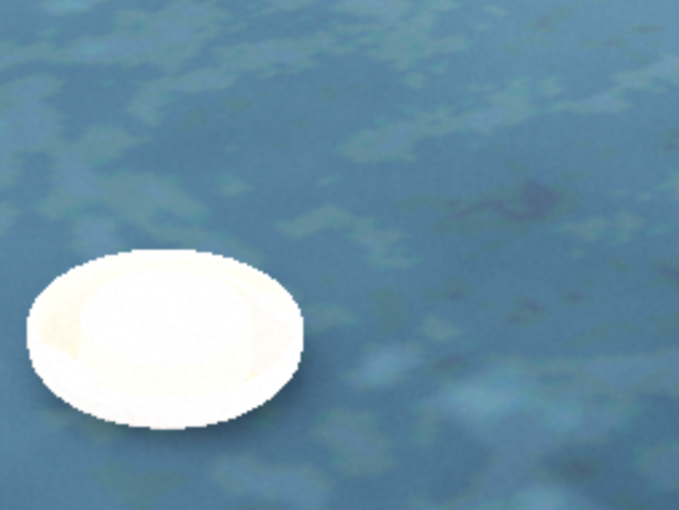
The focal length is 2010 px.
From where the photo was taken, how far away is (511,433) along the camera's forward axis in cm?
21.2

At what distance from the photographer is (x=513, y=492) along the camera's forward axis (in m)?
0.204

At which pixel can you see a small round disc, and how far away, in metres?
(240, 355), 0.211 metres

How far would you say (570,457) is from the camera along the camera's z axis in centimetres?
20.9

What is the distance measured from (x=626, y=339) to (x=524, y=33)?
0.253 feet

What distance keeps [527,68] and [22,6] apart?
7.3 centimetres

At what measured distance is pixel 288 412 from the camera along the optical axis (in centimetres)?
21.3

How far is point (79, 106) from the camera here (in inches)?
10.53

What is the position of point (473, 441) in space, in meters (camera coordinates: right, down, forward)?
(0.014, 0.020, 0.211)

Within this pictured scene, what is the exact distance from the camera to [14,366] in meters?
0.217

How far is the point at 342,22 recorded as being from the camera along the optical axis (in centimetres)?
29.3

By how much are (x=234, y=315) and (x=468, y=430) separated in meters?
0.028

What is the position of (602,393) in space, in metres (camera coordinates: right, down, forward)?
(0.029, 0.015, 0.219)

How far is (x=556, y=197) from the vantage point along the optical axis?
0.254 m
